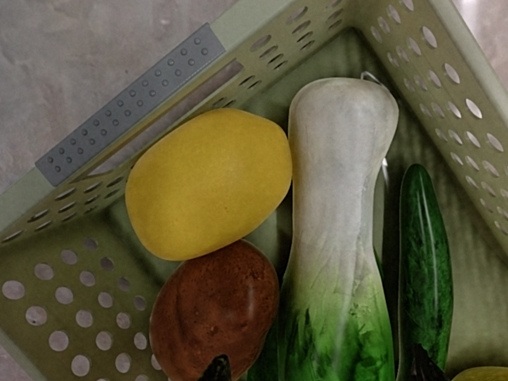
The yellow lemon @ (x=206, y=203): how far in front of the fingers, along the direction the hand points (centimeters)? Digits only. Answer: 5
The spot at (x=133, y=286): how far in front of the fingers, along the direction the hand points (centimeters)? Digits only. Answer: 9
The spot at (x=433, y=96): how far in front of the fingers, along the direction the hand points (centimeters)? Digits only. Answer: 8
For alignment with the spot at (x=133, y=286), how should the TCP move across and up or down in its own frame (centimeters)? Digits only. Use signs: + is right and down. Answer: (-11, 5)
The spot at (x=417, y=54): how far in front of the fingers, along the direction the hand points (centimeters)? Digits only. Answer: 8
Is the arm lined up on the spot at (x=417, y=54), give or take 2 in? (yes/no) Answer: no
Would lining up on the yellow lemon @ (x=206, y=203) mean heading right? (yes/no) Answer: no
